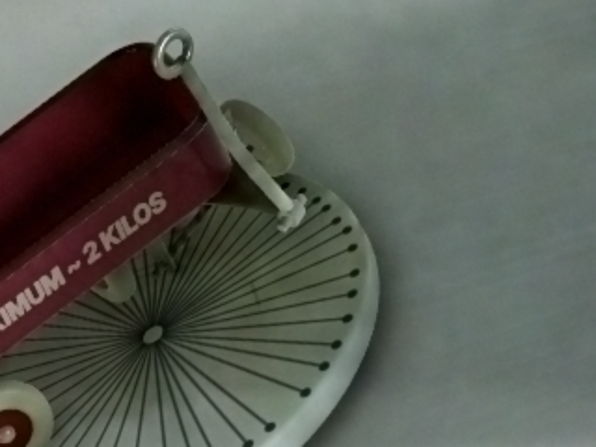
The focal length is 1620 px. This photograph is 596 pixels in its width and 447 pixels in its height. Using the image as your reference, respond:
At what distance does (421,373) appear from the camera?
0.329 meters

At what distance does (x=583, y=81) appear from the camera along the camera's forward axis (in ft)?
1.222

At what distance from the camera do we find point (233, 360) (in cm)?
34.3

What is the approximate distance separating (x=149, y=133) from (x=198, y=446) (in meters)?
0.079

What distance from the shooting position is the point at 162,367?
35.1 centimetres

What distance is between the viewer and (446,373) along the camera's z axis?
0.326m

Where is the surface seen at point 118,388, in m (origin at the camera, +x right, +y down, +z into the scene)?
(-0.039, 0.036, 0.353)

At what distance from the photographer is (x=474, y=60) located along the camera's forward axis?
39.7 cm

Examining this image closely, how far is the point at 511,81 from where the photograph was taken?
384mm

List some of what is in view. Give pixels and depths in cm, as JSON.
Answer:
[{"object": "red trolley", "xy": [105, 127], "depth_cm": 37.1}]

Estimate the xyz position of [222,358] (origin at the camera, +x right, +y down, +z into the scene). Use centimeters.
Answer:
(-1.6, 2.8, 34.5)

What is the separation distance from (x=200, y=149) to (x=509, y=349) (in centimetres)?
7.3

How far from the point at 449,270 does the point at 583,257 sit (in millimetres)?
29

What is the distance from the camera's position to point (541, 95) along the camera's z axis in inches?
14.78
